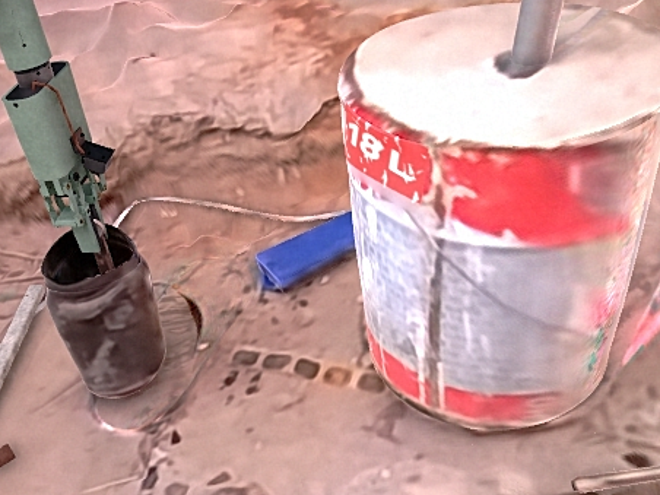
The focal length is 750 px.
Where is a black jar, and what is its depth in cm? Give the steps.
Location: (123, 351)
Opposite edges: (54, 322), (155, 300)
Apparent size = √((155 - 54)² + (322 - 300)²) = 103 px
Physical size ≈ 11.9 cm
Distance from the camera = focal length × physical size / apparent size = 750 × 11.9 / 103 = 86.7 cm
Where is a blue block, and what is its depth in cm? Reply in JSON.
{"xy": [297, 260], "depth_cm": 100.6}
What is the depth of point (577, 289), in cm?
63.9
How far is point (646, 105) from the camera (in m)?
0.56
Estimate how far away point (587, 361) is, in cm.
70.7
